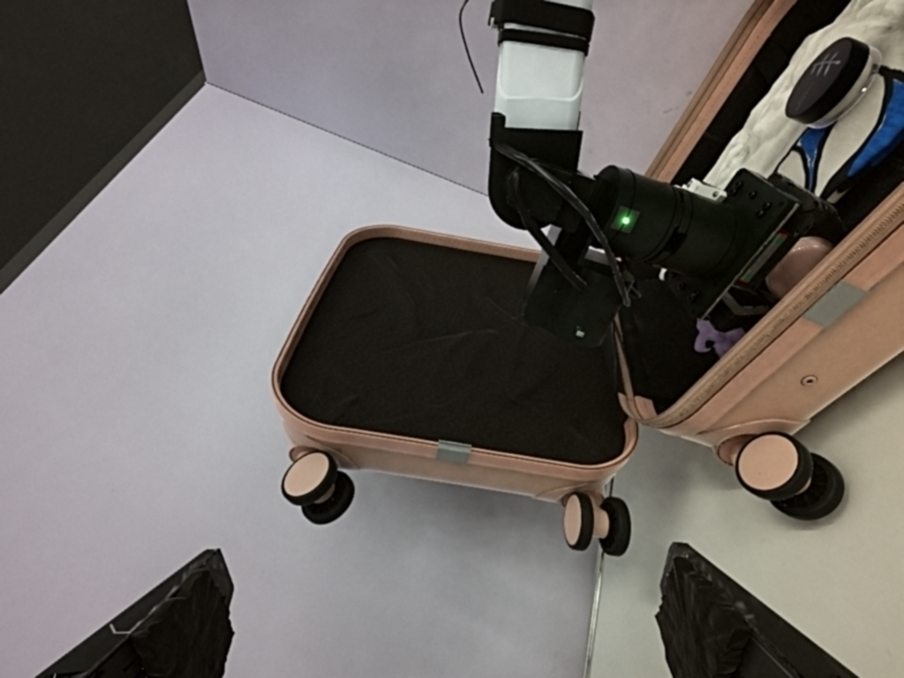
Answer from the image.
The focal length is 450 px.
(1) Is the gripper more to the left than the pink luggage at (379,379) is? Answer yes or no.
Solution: no
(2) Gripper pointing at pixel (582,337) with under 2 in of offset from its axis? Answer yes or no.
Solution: no
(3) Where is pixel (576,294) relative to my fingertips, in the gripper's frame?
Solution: right 3.6 in, down 1.2 in and forward 9.9 in
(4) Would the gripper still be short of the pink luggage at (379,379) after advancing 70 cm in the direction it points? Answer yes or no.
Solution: no
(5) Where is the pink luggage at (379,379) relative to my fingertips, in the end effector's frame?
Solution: left 3.4 in, down 7.3 in and forward 15.0 in
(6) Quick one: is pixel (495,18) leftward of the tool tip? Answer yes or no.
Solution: no
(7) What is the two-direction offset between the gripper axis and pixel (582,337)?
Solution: right 3.9 in and down 2.6 in
